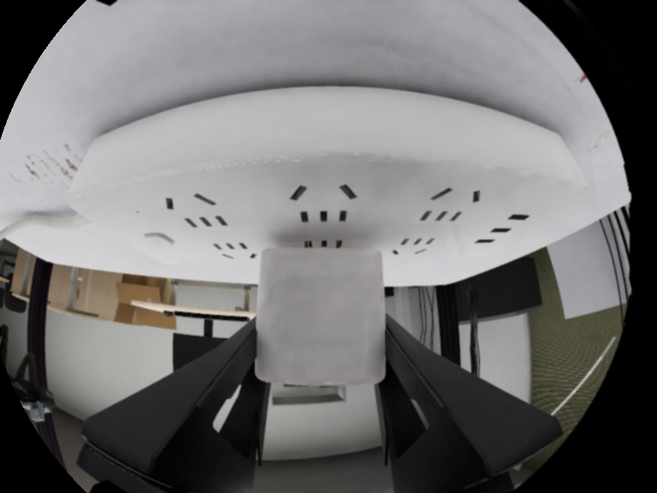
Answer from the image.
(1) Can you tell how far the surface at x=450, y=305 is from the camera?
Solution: 1131 millimeters.
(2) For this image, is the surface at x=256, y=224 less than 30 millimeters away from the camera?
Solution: No.
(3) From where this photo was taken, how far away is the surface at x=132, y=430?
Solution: 23 millimeters.
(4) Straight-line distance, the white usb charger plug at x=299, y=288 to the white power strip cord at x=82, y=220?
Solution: 150 millimeters.
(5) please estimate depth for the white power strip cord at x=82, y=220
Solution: 92 millimeters.
